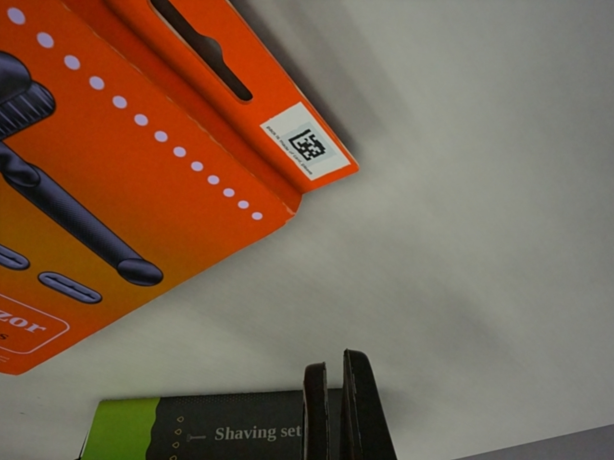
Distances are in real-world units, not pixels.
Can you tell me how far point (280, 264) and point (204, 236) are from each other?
55 mm

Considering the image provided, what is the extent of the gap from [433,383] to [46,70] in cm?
27.1

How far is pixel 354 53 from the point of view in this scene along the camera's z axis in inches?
4.42

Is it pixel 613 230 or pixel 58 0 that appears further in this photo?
pixel 613 230

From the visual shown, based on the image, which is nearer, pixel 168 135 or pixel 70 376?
pixel 168 135

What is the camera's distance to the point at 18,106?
0.310 feet

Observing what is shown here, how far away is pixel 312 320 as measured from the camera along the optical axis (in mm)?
212

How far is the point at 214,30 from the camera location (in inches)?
3.52

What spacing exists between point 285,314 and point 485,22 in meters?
0.152

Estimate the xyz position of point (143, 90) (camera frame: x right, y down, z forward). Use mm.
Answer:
(-37, -32, 93)

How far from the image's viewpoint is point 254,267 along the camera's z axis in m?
0.179

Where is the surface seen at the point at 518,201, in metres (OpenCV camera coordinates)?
(0.081, -0.011, 0.154)

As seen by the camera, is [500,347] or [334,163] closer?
[334,163]

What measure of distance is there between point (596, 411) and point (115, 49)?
1.310ft

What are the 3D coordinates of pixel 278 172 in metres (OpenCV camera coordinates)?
(-0.009, -0.017, 0.121)

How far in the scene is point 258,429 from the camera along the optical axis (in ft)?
0.844

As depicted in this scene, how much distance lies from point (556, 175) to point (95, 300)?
0.573ft

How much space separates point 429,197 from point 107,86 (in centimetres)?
11.1

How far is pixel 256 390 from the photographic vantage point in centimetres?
27.3

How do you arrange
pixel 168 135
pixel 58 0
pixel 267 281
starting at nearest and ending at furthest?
pixel 58 0 < pixel 168 135 < pixel 267 281

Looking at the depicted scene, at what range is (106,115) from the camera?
3.81 inches

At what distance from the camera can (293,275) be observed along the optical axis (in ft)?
0.603

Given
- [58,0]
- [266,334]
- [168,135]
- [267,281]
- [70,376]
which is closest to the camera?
[58,0]
